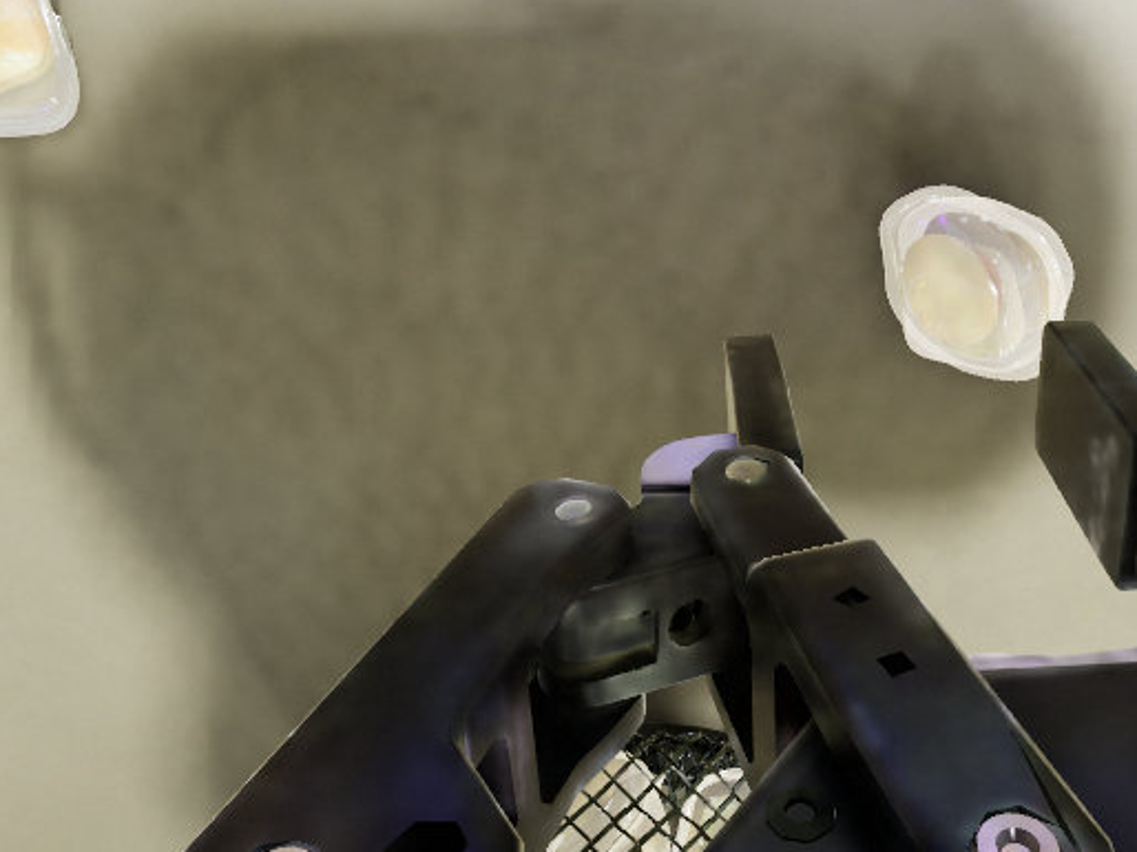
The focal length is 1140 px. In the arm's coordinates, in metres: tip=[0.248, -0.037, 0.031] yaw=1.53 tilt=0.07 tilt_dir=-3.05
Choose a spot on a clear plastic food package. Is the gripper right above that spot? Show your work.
Clear plastic food package: at (989, 321)
Where the gripper would land: (825, 227)
Error right in the picture ≈ 0.031 m
Error up in the picture ≈ -0.013 m
Picture right, in the arm's axes = (cos(yaw), sin(yaw)) = (cos(1.53), sin(1.53)) = (0.041, 0.999)
Picture up, in the arm's axes = (-sin(yaw), cos(yaw)) = (-0.999, 0.041)
Move = error right × picture right + error up × picture up = 0.031 × (0.041, 0.999) + (-0.013) × (-0.999, 0.041) = (0.014, 0.030) m
Target = tip + move = (0.248, -0.037) + (0.014, 0.030) = (0.262, -0.007) m
Distance to move = √(0.014² + 0.030²) = 0.033 m
Lined up (within 0.02 m)? 0.033 ≥ 0.02, so no
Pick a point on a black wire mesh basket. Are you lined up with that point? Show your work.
Black wire mesh basket: at (671, 733)
Where the gripper would land: (825, 227)
Error right in the picture ≈ -0.043 m
Error up in the picture ≈ -0.133 m
Picture right, in the arm's axes = (cos(yaw), sin(yaw)) = (cos(1.53), sin(1.53)) = (0.041, 0.999)
Picture up, in the arm's axes = (-sin(yaw), cos(yaw)) = (-0.999, 0.041)
Move = error right × picture right + error up × picture up = -0.043 × (0.041, 0.999) + (-0.133) × (-0.999, 0.041) = (0.131, -0.048) m
Target = tip + move = (0.248, -0.037) + (0.131, -0.048) = (0.379, -0.085) m
Distance to move = √(0.131² + (-0.048)²) = 0.140 m
Lined up (within 0.02 m)? 0.140 ≥ 0.02, so no
